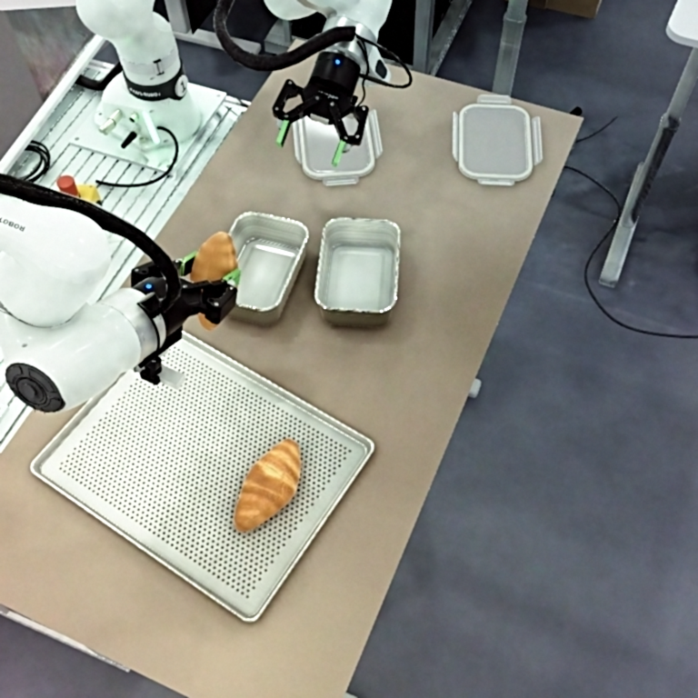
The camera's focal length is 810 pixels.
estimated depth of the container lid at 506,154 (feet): 4.9
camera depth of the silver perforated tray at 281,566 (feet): 3.6
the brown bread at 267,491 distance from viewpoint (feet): 3.6
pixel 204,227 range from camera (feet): 4.7
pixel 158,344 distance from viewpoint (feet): 3.2
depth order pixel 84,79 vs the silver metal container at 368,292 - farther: pixel 84,79
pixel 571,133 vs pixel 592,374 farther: pixel 592,374
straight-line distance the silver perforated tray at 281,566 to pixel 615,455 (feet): 4.3
